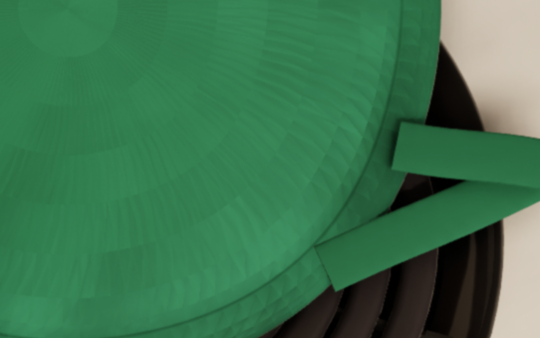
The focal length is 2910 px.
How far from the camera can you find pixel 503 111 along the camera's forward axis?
0.762 metres

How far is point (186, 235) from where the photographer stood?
28.91 inches

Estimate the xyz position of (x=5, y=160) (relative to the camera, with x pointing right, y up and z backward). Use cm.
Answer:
(-6.7, 0.2, -73.9)

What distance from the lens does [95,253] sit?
73.3 centimetres

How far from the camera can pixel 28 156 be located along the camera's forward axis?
2.424 ft

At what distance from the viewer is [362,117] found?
74.3 centimetres

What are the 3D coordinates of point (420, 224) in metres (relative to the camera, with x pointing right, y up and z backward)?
(0.038, -0.014, -0.734)

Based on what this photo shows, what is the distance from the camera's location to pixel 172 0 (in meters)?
0.749

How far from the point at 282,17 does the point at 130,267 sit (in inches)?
3.00

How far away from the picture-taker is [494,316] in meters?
0.750

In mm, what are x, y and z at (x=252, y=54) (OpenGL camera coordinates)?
(-4, 29, -746)

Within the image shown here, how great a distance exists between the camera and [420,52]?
0.747 metres

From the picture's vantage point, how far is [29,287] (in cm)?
73.0

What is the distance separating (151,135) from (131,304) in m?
0.044
